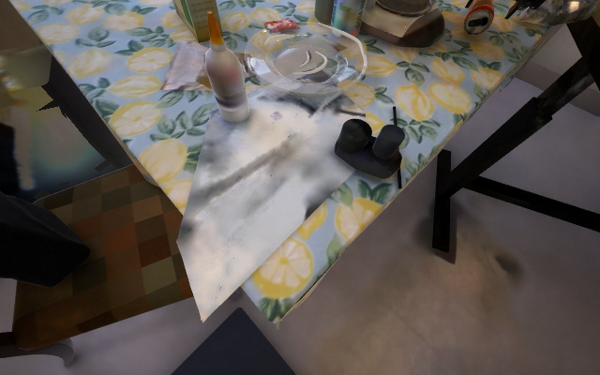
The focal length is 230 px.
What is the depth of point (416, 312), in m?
0.942
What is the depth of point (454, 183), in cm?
108.4
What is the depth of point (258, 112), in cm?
38.8
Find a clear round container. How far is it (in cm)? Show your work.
Location: (291, 67)
Endpoints: (244, 59), (367, 59)
Apparent span = 367 - 244 = 123 px
Real span ≈ 23.5 cm
Depth = focal length · real span / apparent span = 230 · 23.5 / 123 = 43.9 cm
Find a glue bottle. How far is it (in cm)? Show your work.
Location: (225, 92)
Endpoints: (218, 45), (237, 122)
Apparent span = √((237 - 218)² + (122 - 45)²) = 79 px
Real span ≈ 11.0 cm
Depth = focal length · real span / apparent span = 230 · 11.0 / 79 = 32.0 cm
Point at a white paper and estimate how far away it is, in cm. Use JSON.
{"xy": [220, 222], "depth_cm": 29.0}
